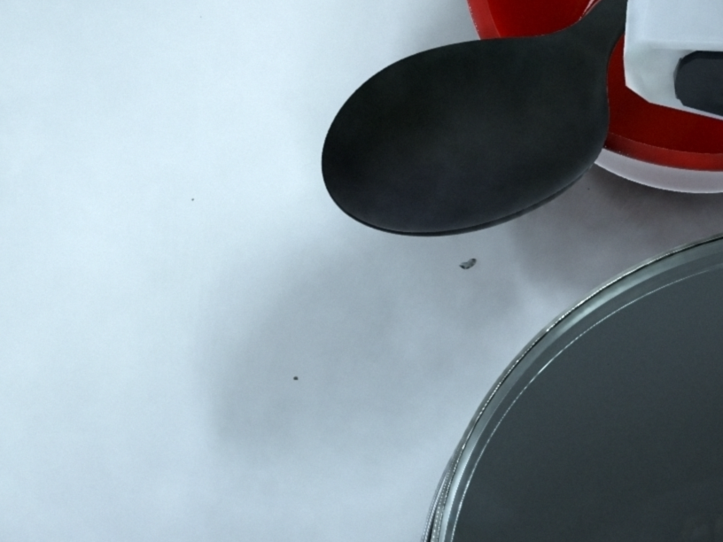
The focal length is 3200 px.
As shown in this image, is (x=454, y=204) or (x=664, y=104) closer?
(x=664, y=104)

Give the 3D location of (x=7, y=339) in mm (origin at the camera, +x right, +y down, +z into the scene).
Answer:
(-117, 23, 1061)

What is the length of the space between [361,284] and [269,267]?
31 millimetres

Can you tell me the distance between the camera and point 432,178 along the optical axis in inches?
40.16

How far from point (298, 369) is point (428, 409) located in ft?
0.149

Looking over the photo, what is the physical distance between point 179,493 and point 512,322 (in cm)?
12.7

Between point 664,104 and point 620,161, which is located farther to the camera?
point 620,161

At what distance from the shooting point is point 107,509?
40.40 inches

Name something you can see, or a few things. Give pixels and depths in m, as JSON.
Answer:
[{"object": "black utensil", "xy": [425, 133], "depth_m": 1.031}]

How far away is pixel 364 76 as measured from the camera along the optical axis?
3.681 feet

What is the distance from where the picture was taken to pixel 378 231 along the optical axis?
108.6cm

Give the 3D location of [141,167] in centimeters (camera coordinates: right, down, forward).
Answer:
(-7.6, -3.5, 110.0)

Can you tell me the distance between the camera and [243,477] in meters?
1.033

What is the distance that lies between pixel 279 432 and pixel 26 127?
0.497ft

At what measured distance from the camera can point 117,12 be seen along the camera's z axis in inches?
44.77

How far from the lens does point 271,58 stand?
3.695ft

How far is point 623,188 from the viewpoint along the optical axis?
3.597ft

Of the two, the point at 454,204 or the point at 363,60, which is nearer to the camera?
the point at 454,204
